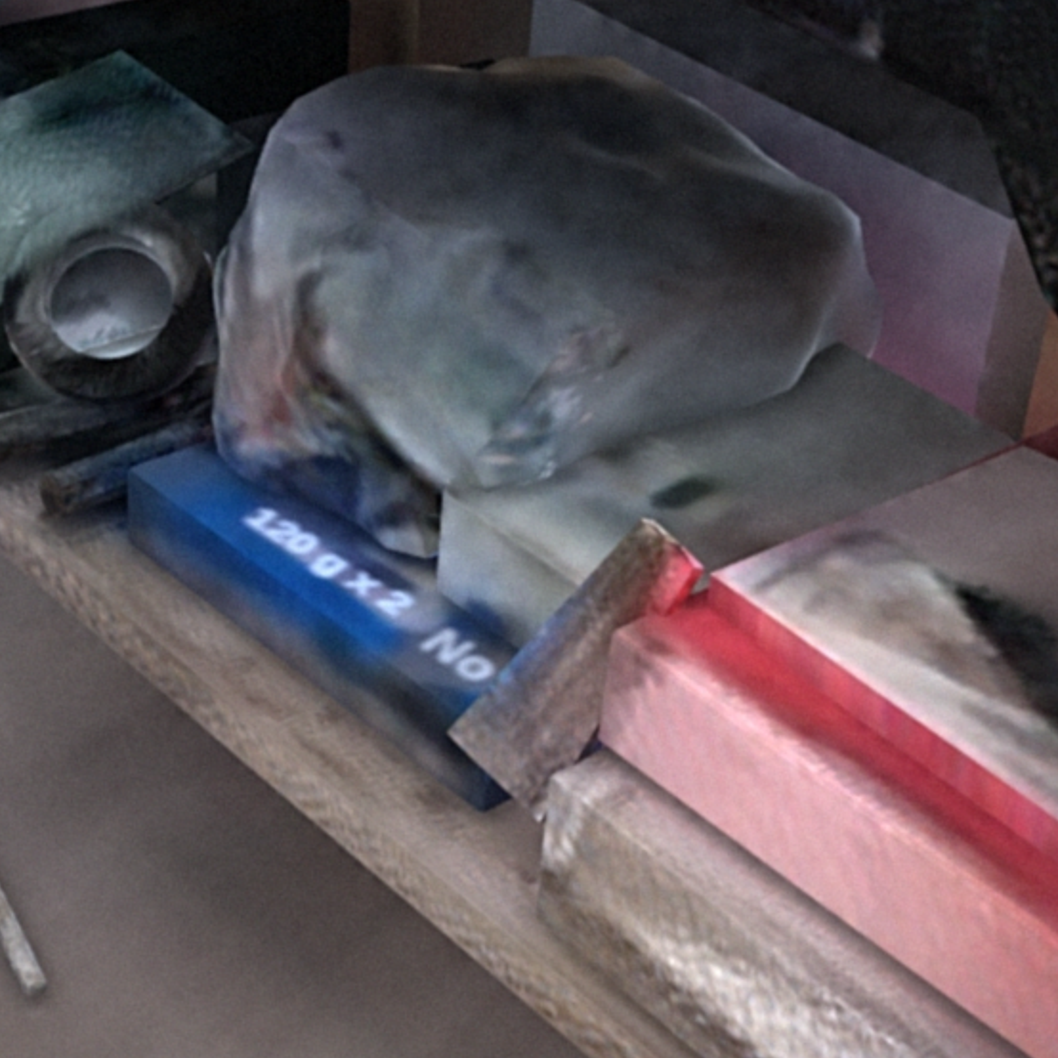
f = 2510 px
The real width of the bag at (390,329) is about 215 millimetres.
Between the red pink slab at (776,724) and the bag at (390,329), the distance is 201 millimetres.
Of the bag at (390,329) and the red pink slab at (776,724), the one farther from the camera is the bag.
